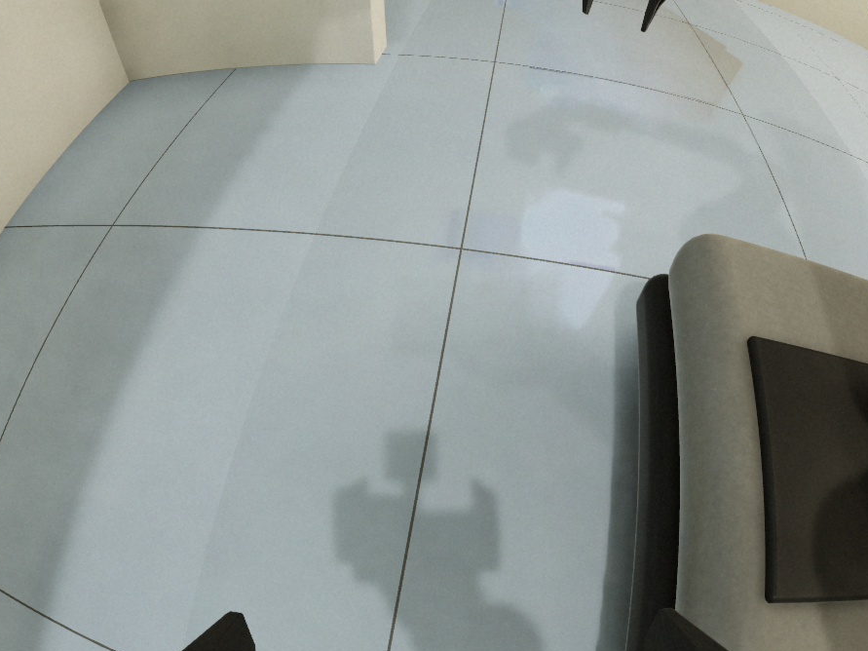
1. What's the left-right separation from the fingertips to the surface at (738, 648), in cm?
Around 18.1 cm to the right.
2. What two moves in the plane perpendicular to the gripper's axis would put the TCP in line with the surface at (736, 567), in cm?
Shift 18.7 cm to the right and 12.9 cm down.
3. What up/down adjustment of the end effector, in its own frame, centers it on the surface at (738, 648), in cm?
Move 15.9 cm down.
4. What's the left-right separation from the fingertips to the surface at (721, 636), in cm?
Around 17.3 cm to the right.
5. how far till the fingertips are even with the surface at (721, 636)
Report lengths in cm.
About 9.8 cm along the axis.
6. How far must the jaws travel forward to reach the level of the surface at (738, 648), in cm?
About 8.7 cm.
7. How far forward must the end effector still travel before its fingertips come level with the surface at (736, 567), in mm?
The surface at (736, 567): 129 mm.
